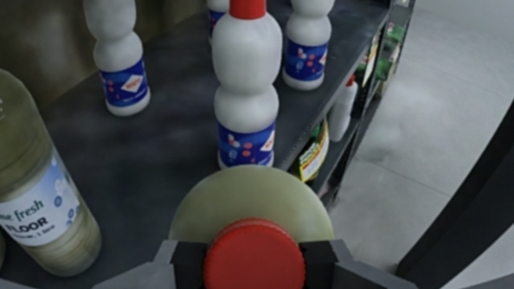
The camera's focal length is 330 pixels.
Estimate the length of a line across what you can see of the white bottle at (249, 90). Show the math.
Actual span ~ 5.7 cm
Opposite edges: (217, 90), (275, 90)
Span in the image = 275 - 217 = 58 px
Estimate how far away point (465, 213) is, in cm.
67.0
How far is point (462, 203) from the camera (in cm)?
70.6
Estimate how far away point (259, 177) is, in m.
0.14
